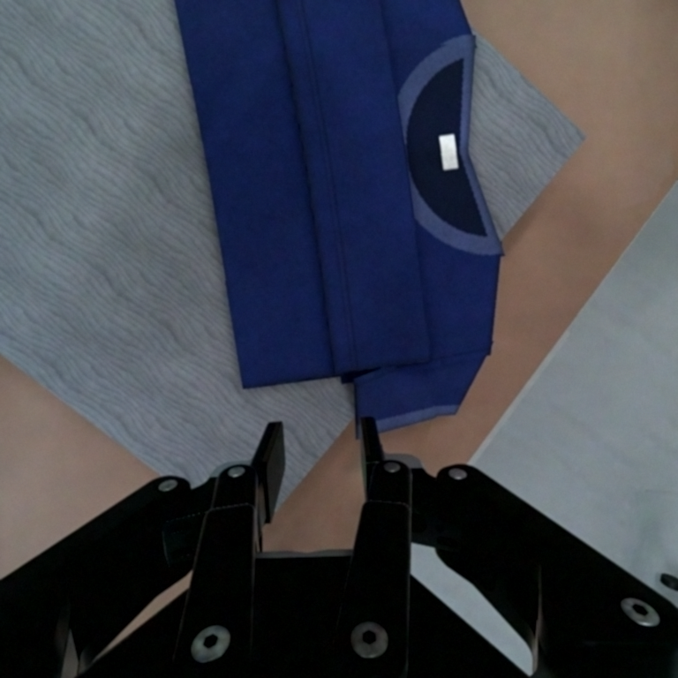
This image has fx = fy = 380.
Between the point at (261, 537) and the point at (325, 387), the lens is nearest to the point at (261, 537).
The direct distance between the point at (237, 11) and the point at (37, 114) works out to 16.9 cm.
In this photo, of the point at (500, 471) and the point at (37, 114), the one closer to the camera is the point at (37, 114).
The range from the camera to the point at (392, 324) is 29.7 cm.
In this image, the depth of the point at (237, 11) is roughly 28.3 cm.
